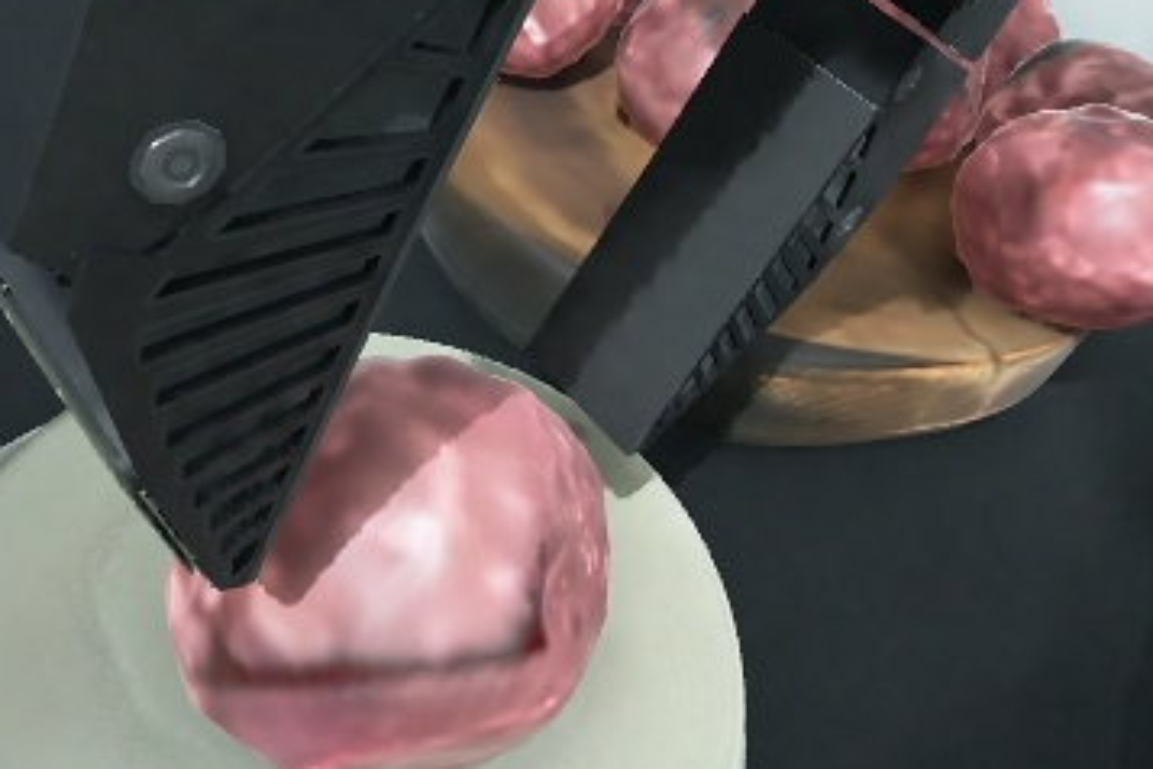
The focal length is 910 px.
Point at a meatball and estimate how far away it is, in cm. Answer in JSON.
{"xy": [1038, 192], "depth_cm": 24.3}
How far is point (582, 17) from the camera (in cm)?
26.9
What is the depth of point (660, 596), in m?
0.17
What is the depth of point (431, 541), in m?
0.11
